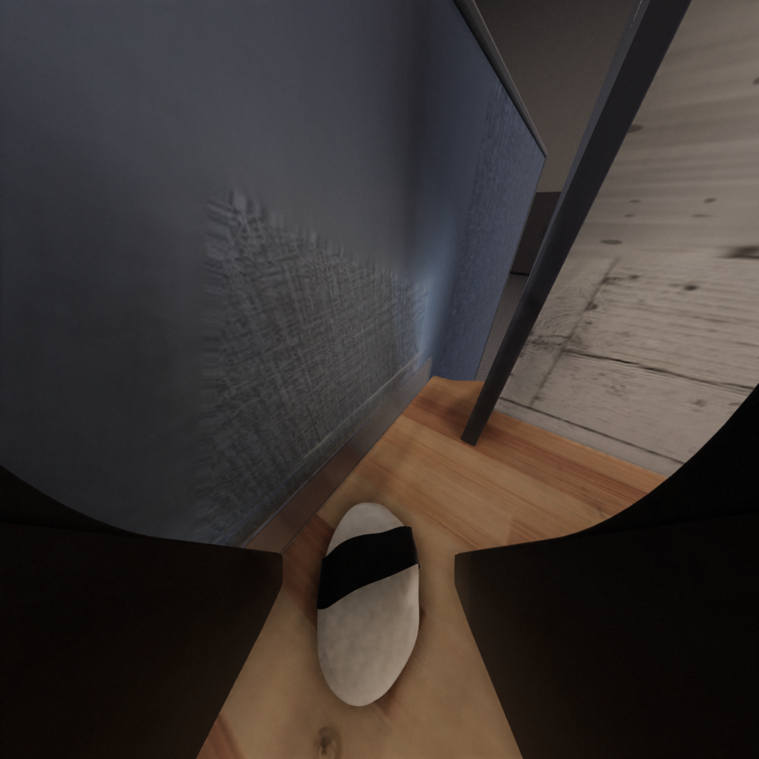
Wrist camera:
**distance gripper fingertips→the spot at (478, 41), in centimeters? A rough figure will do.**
32 cm

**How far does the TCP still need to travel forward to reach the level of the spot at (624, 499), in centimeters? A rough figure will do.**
4 cm

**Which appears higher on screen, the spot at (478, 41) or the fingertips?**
the spot at (478, 41)

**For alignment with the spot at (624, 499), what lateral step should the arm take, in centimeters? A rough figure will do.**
15 cm to the right

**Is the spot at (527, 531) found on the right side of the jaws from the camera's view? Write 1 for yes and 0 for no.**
1

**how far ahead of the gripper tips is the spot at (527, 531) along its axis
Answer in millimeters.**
32 mm

